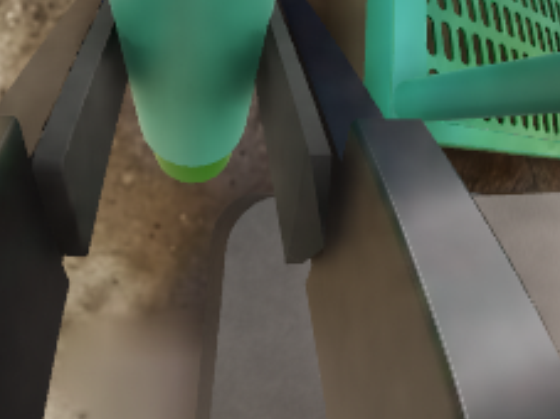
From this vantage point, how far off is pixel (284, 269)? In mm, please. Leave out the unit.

253

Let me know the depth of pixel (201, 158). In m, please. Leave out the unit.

0.092

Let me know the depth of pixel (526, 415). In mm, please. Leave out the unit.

21

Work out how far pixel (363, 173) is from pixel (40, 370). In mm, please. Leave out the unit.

34

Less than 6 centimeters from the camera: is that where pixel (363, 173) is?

yes

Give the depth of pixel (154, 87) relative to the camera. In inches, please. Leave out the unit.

2.5

